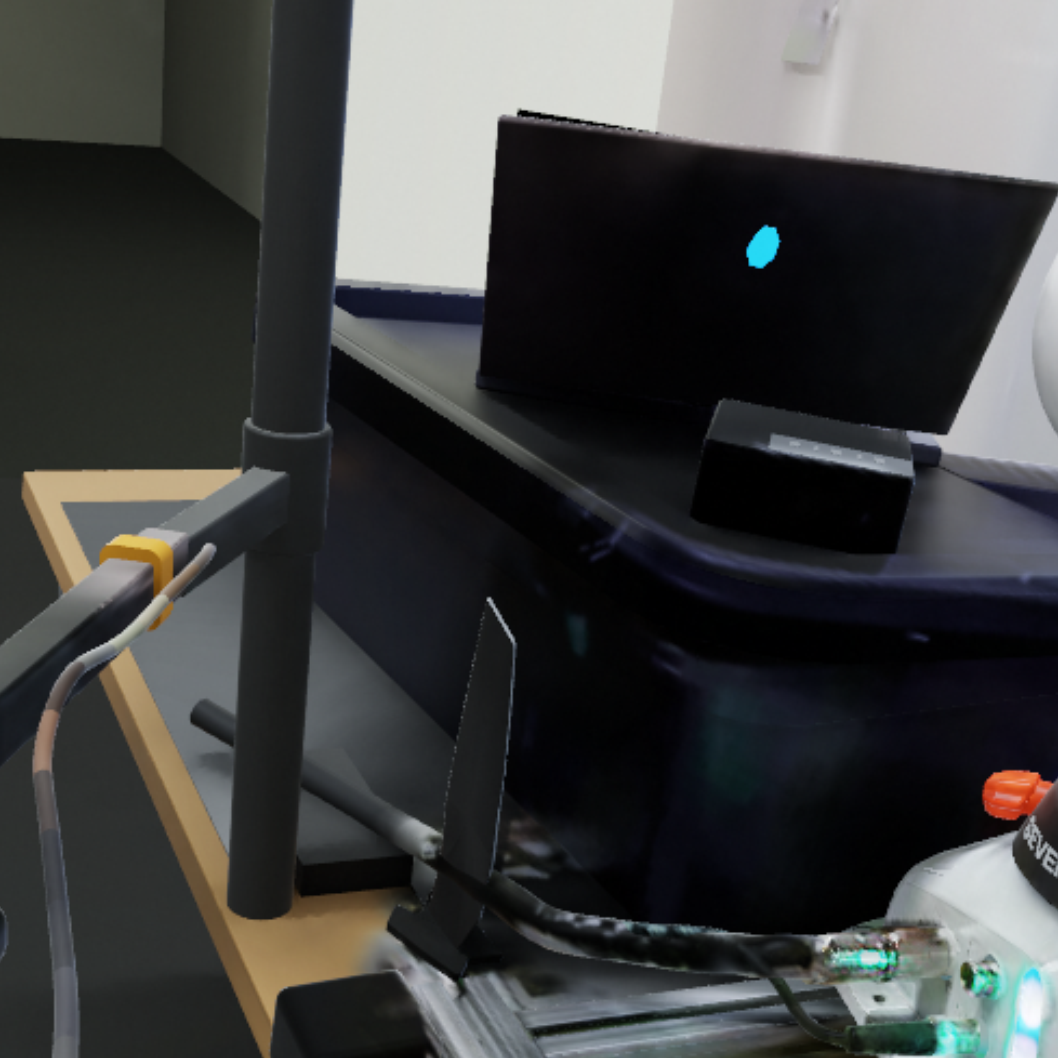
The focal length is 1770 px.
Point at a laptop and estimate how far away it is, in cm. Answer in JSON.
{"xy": [918, 269], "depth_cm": 101.1}
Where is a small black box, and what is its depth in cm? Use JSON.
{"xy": [838, 509], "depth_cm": 91.7}
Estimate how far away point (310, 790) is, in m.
1.022
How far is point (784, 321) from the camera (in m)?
1.063
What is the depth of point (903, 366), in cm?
108.3
